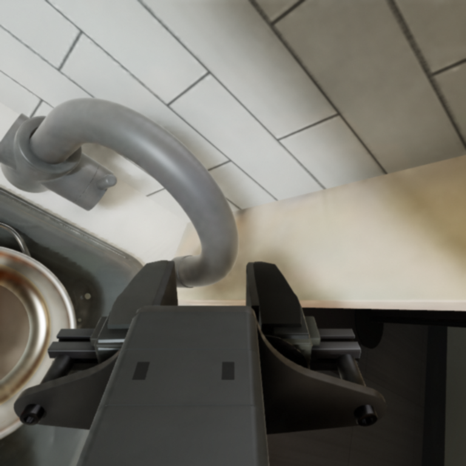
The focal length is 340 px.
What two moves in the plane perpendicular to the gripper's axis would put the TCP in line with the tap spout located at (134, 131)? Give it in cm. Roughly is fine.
3 cm to the left; 6 cm up
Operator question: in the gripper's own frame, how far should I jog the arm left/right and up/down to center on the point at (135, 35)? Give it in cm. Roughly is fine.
3 cm to the left; 10 cm up
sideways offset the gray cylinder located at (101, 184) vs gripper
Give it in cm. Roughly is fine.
7 cm to the left
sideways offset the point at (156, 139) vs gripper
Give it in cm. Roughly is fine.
2 cm to the left
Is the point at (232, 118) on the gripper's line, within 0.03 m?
no
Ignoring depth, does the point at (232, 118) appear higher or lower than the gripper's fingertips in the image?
higher
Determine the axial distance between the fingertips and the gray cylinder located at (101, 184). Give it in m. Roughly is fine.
0.08 m
